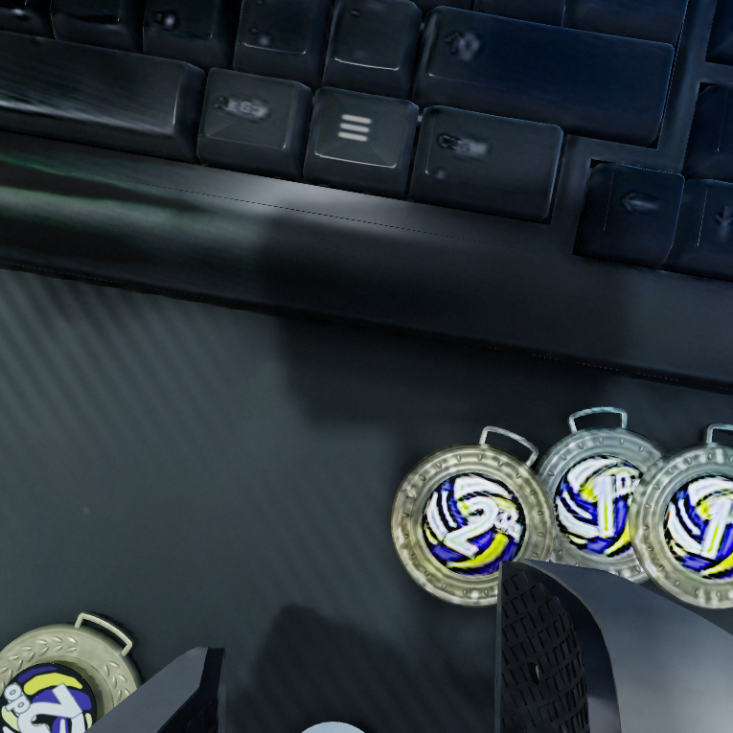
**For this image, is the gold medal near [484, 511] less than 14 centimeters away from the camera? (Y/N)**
Y

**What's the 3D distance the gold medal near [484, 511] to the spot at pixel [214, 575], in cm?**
About 6.3 centimeters.

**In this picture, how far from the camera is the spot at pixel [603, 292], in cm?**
Roughly 10.6 centimeters from the viewpoint.

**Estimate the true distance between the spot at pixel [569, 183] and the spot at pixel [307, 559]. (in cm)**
It comes to 10.0 centimeters.

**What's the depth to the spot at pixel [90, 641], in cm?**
Roughly 11.3 centimeters from the viewpoint.

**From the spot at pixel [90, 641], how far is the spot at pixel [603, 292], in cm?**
They're about 13.6 centimeters apart.

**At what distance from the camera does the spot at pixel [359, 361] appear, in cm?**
Roughly 11.7 centimeters.

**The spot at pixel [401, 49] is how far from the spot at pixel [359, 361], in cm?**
It's about 6.4 centimeters.

